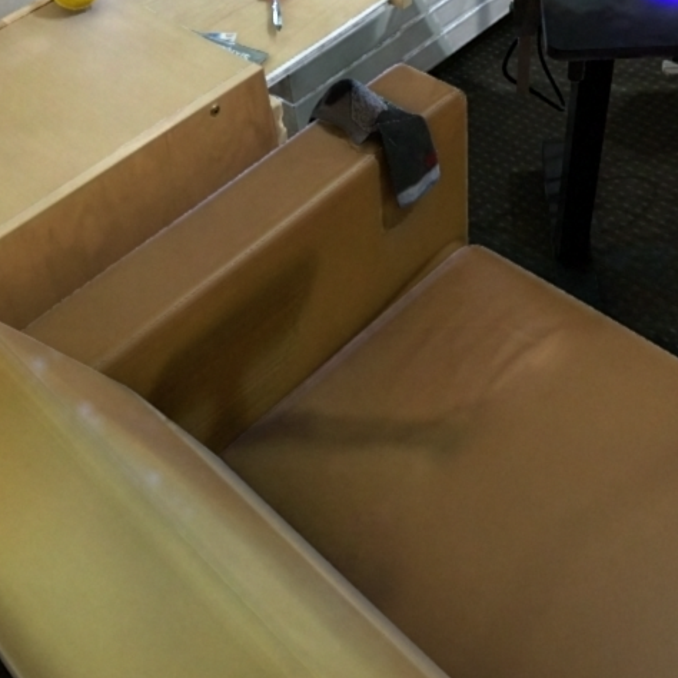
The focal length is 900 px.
How far back from the lens is the dark grey sock at 361,115 (cm)?
Answer: I'd say 98.8 centimeters.
How far back from the lens is pixel 664,109 (cm)?
Answer: I'd say 201.3 centimeters.
How far back from the lens is pixel 422,228 (cm)?
Answer: I'd say 115.1 centimeters.
How far back from the lens is pixel 677,458 (cm)?
Answer: I'd say 98.2 centimeters.
How far back from the lens is pixel 205,309 (cm)?
Answer: I'd say 91.9 centimeters.
